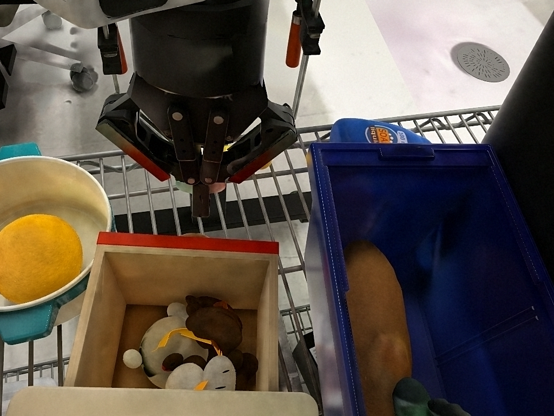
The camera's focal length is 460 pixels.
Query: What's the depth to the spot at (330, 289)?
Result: The depth is 25.1cm.
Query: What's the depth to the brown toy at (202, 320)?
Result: The depth is 30.1cm.
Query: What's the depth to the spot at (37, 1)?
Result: The depth is 17.1cm.
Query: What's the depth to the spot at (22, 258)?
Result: The depth is 30.4cm.
